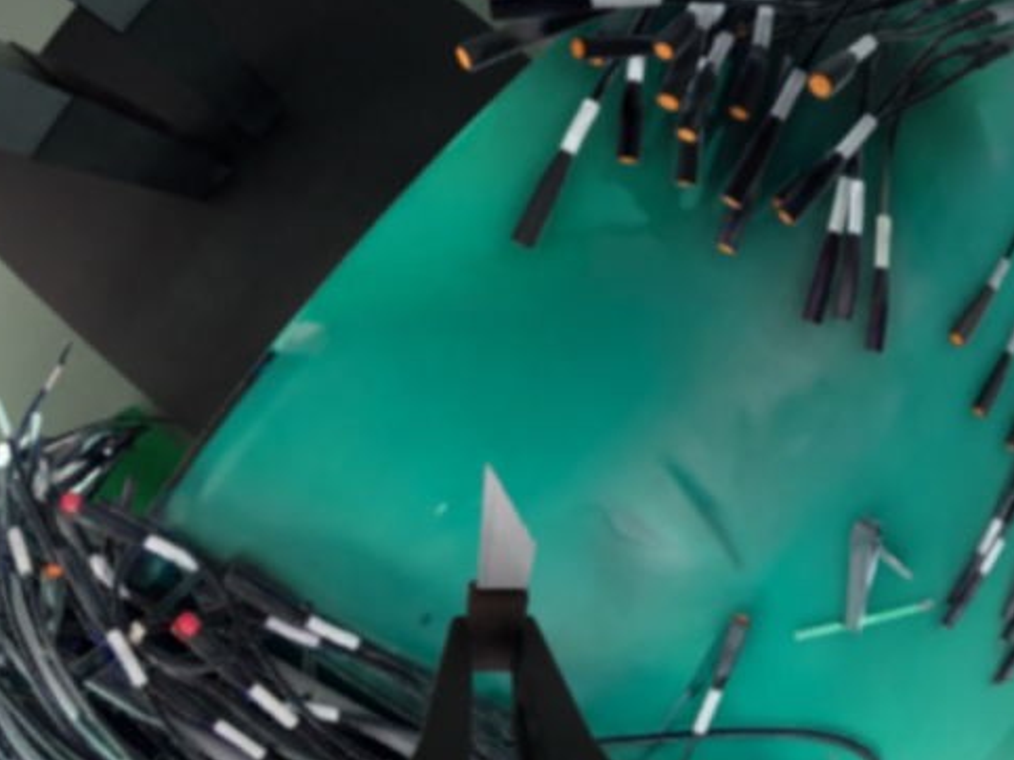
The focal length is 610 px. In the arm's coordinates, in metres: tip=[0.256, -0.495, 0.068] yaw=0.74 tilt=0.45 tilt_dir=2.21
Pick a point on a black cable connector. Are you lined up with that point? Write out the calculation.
Black cable connector: pixel (970, 322)
Spot straight below the gripper: (457, 472)
Offset right in the image: about 0.224 m
Offset up in the image: about 0.063 m
Image right, in the arm's axes = (cos(yaw), sin(yaw)) = (cos(0.74), sin(0.74)) = (0.738, 0.674)
Image up, in the arm's axes = (-sin(yaw), cos(yaw)) = (-0.674, 0.738)
Move = offset right * image right + offset up * image up = 0.224 * (0.738, 0.674) + 0.063 * (-0.674, 0.738) = (0.123, 0.197) m
Target = tip + move = (0.256, -0.495) + (0.123, 0.197) = (0.379, -0.298) m
Distance to move = sqrt(0.123^2 + 0.197^2) = 0.232 m
Lined up (within 0.02 m)? 0.232 >= 0.02, so no
